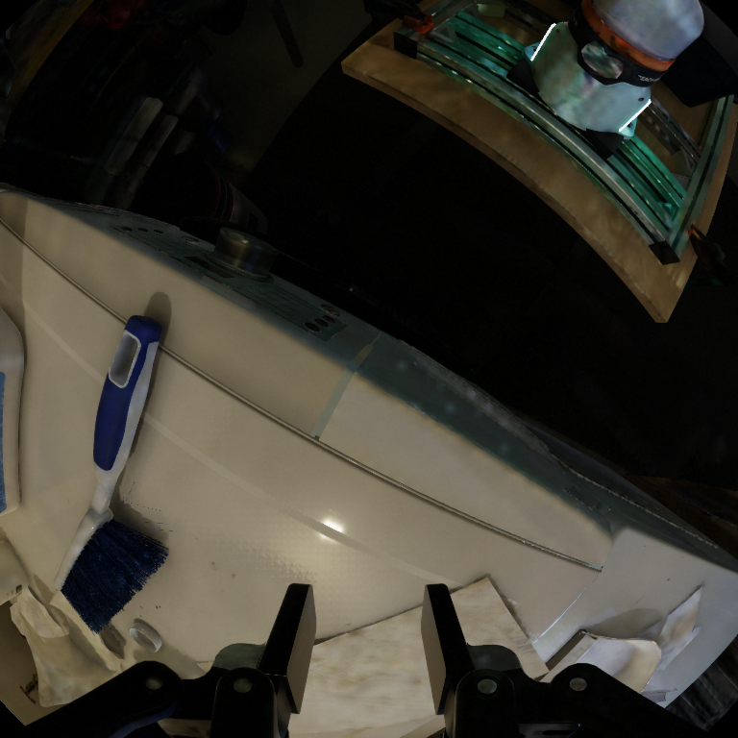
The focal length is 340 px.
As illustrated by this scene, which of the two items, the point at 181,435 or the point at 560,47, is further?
the point at 560,47

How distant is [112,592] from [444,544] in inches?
9.52

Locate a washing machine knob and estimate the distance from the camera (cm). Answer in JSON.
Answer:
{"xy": [240, 249], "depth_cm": 22.1}

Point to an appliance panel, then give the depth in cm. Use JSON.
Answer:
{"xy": [434, 437], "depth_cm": 16.8}

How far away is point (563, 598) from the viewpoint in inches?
6.77

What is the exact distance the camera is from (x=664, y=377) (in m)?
1.100

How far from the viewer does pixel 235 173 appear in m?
1.158

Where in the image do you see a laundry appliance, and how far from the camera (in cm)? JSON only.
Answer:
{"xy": [644, 501], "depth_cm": 54.0}

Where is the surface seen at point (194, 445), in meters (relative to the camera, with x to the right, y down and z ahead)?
(-0.102, 0.045, 0.178)

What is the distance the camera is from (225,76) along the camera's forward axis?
1.109 meters

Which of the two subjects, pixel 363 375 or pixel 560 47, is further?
pixel 560 47

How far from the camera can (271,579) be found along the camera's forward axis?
187mm

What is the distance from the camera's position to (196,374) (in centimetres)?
17.4

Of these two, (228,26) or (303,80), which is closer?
(228,26)

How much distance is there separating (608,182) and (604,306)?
0.984 meters

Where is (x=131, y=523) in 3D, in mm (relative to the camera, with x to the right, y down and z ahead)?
(-177, 115, 193)

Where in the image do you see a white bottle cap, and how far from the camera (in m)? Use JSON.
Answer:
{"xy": [145, 641], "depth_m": 0.208}

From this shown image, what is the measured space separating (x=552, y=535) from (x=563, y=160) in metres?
0.455

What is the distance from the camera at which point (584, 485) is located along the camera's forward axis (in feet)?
1.178

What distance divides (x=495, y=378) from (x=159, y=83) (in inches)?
56.97

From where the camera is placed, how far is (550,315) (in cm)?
112.3
